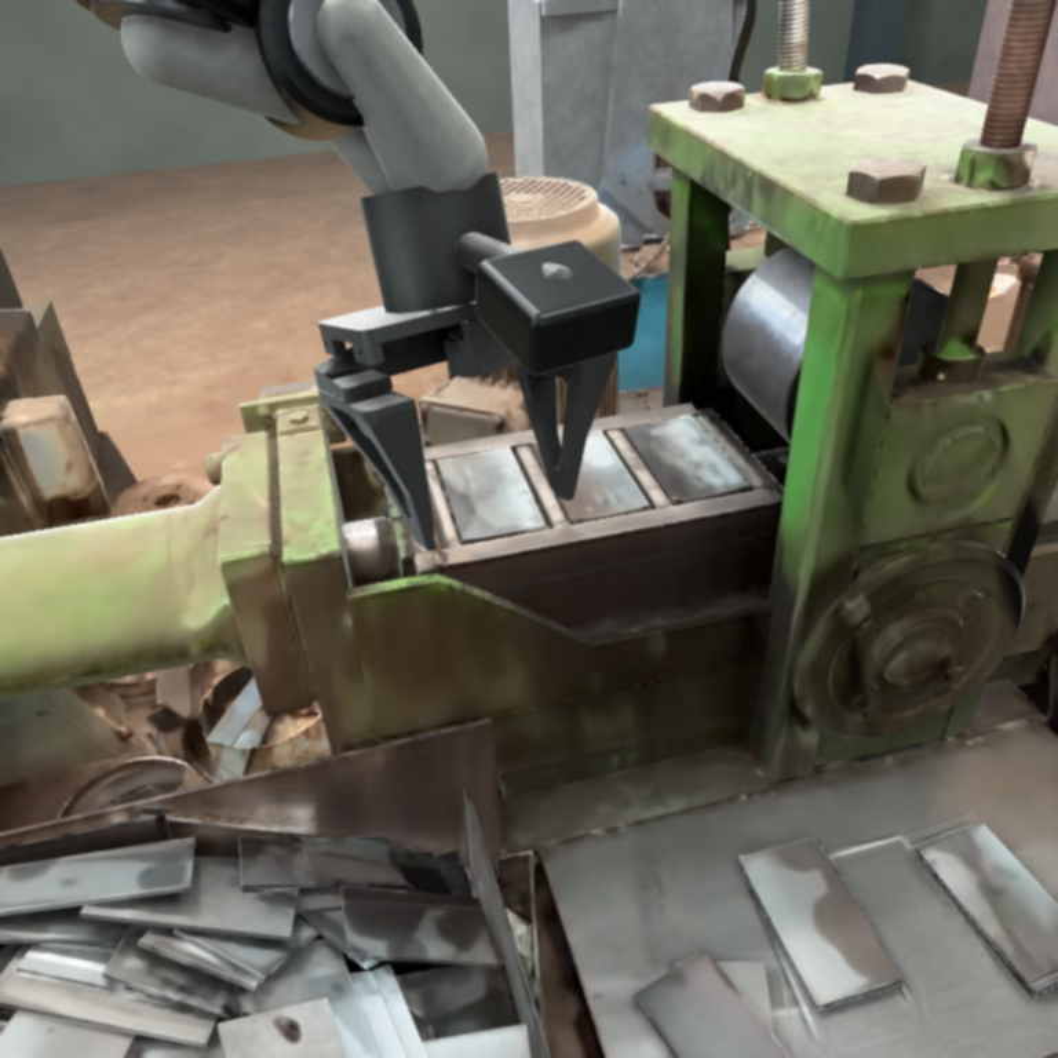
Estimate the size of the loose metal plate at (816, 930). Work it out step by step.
True size ≈ 11.3 cm
Opposite edges: (781, 844), (859, 994)
Size in the image = √((859 - 781)² + (994 - 844)²) = 169 px
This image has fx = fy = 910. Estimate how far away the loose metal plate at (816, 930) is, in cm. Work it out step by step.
Distance = focal length · true size / size in the image = 910 · 11.3 / 169 = 60.8 cm
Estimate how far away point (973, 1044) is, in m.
0.566
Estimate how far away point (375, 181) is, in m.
0.360
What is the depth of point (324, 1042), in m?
0.489
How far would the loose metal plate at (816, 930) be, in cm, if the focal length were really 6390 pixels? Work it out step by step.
Distance = focal length · true size / size in the image = 6390 · 11.3 / 169 = 427.3 cm
